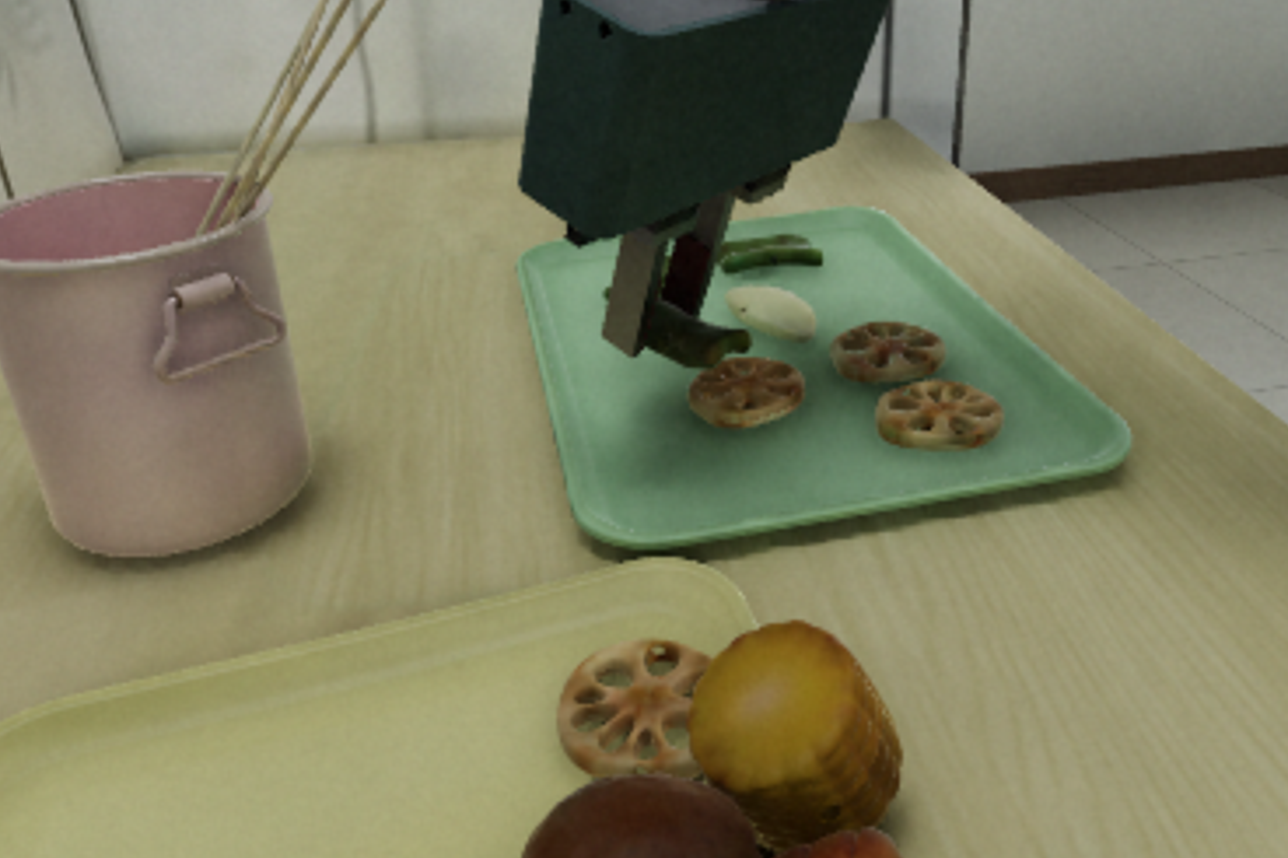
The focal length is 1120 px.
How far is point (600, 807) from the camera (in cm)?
24.3
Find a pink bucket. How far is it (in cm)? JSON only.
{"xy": [141, 450], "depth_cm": 36.8}
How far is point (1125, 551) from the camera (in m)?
0.393
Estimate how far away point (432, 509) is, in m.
0.418
